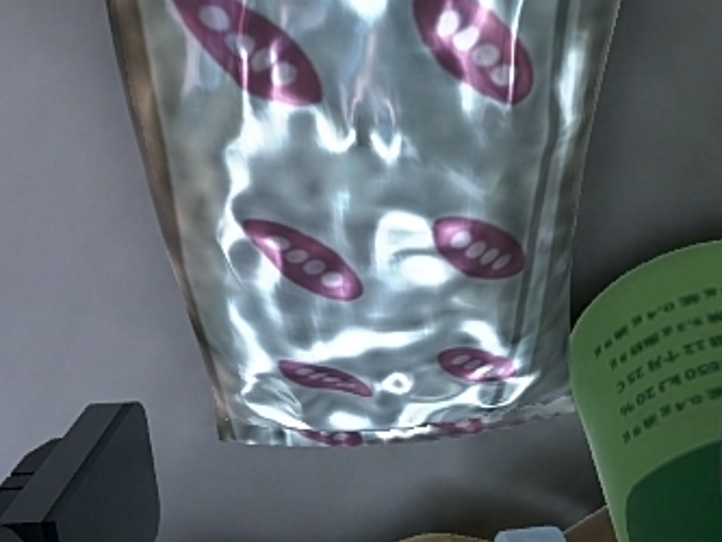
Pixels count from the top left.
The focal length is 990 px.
Operator: Estimate how far from the lens pixel (298, 452) is. [cm]
Robot: Looks like 27.4 centimetres.
Operator: What distance is pixel (274, 105) from the camera at? [cm]
Robot: The camera is 15.4 centimetres from pixel (274, 105).
Operator: Given 20 centimetres, is pixel (404, 478) nearer the camera than that? Return a boolean.
Robot: False
Operator: Please determine whether pixel (443, 230) is closer to the camera than pixel (705, 181). Return a boolean.
Robot: True
Operator: What distance is pixel (645, 402) from the camera at? [cm]
Robot: Approximately 19.2 centimetres.
